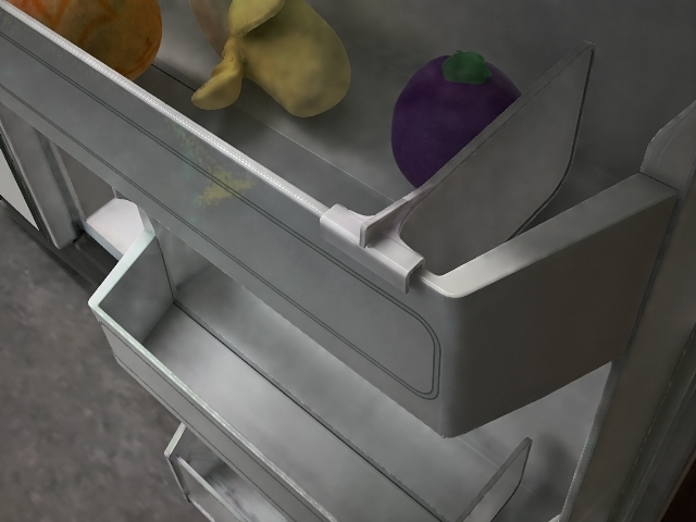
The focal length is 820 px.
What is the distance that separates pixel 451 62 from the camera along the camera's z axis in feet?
1.209

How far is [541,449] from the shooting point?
626 mm

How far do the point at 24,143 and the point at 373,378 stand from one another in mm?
1081

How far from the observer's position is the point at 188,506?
1240mm

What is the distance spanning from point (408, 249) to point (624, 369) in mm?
146

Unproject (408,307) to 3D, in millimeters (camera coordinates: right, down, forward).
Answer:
(21, 16, 284)

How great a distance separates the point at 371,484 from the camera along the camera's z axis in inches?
26.35

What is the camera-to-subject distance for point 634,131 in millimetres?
391

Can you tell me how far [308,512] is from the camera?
23.36 inches

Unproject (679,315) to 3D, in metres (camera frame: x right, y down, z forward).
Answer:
(0.152, 0.025, 0.378)

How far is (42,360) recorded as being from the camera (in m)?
1.430

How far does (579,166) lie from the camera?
0.414m

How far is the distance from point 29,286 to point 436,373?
54.86 inches

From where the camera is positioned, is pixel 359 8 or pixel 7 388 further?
pixel 7 388

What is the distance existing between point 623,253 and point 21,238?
1526 millimetres

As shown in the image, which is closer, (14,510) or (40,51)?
(40,51)

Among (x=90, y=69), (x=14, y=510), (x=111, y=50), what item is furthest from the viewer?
(x=14, y=510)
